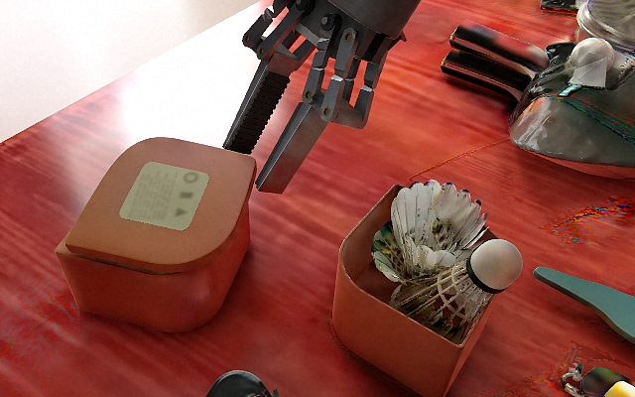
[INFO] depth order the white shuttlecocks at column 443, row 215 vs the point at column 482, row 78 - farther: The point at column 482, row 78.
[INFO] the point at column 634, row 290/the labelled lid at column 156, row 219 farther from lens: The point at column 634, row 290.
[INFO] distance camera to the point at column 111, row 315: 0.391 m.
[INFO] the teal paddle-shaped utensil at column 619, row 307 → the labelled lid at column 156, row 219 length: 0.316 m.
[INFO] the teal paddle-shaped utensil at column 619, row 307 camera distance: 0.399 m.
[INFO] straight-line distance the white shuttlecocks at column 443, row 215 to the point at column 240, row 318: 0.155 m.
